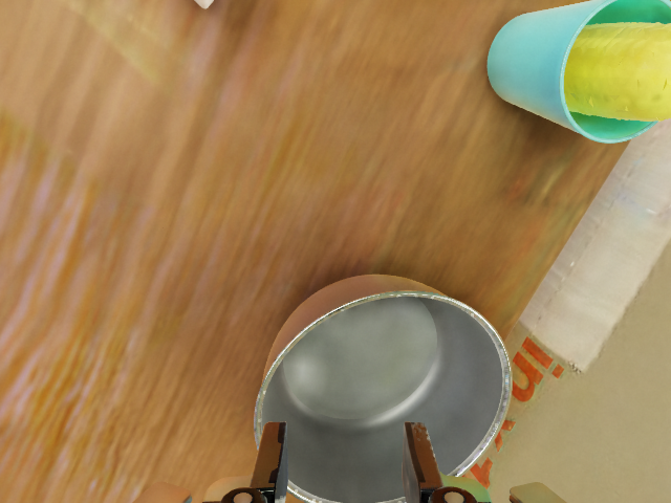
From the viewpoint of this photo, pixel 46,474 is 27.9cm away.
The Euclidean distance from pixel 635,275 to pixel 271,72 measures 20.5cm.
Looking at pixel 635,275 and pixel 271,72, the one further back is pixel 635,275.
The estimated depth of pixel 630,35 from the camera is 17.8cm.
